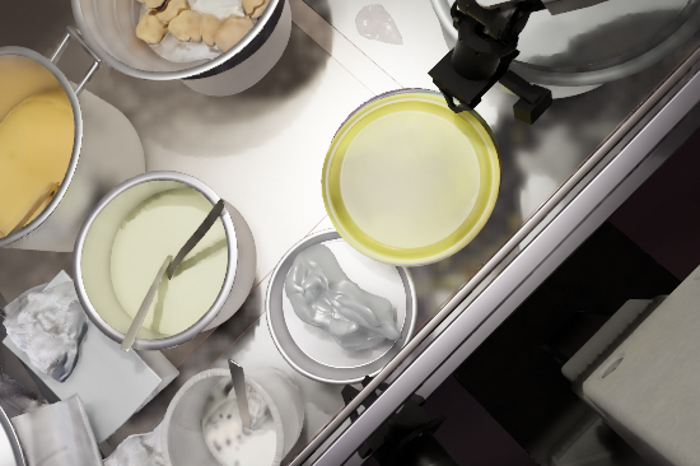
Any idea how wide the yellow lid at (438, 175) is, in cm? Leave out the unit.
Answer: 25.3
